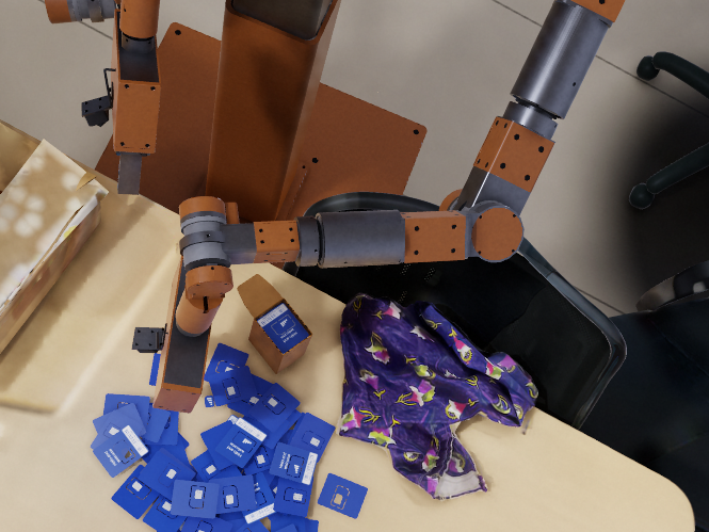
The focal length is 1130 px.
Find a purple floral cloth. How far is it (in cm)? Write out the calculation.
Position in the image: (398, 412)
Opposite edges: (382, 448), (461, 330)
Apparent span = √((461 − 382)² + (448 − 330)²) = 142 px
Actual span ≈ 18.8 cm
Distance from the camera = focal length × actual span ÷ apparent span = 1130 × 18.8 ÷ 142 = 149.6 cm
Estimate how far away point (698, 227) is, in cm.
268.7
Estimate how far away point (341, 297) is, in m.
1.61
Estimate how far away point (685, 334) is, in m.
1.98
